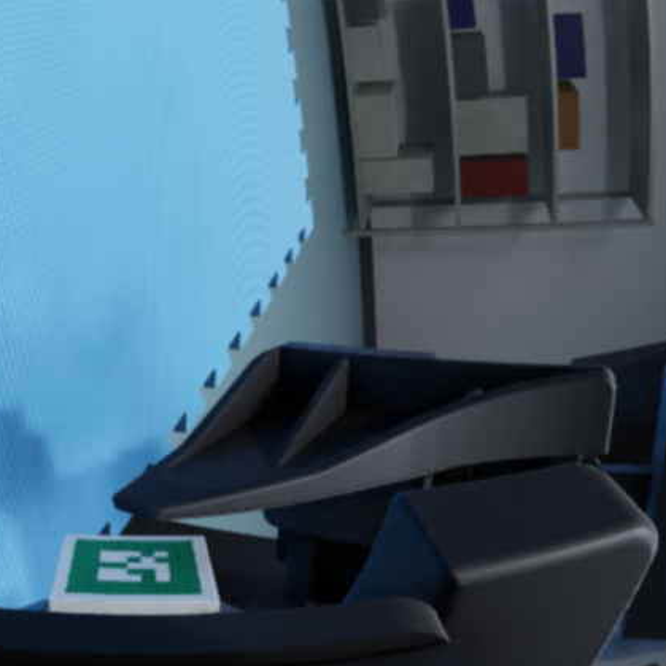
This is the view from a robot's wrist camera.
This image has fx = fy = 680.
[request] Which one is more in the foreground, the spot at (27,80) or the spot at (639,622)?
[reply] the spot at (639,622)
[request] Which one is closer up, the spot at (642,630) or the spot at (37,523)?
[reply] the spot at (642,630)
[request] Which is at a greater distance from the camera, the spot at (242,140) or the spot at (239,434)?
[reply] the spot at (242,140)
